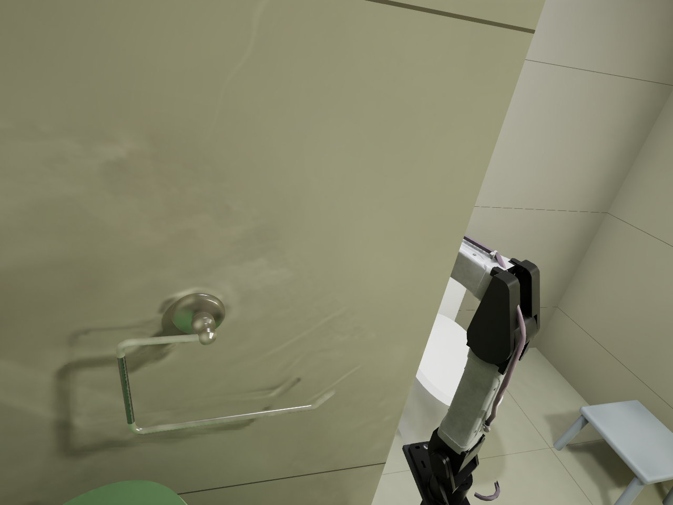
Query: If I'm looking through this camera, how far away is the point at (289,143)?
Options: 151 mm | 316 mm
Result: 316 mm
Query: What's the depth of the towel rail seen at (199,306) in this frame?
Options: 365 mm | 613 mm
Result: 365 mm
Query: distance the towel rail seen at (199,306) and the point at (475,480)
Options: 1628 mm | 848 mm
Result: 1628 mm
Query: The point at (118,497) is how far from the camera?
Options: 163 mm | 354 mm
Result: 354 mm
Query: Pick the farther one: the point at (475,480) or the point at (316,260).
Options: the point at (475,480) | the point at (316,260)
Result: the point at (475,480)
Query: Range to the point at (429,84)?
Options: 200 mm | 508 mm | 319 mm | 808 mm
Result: 319 mm
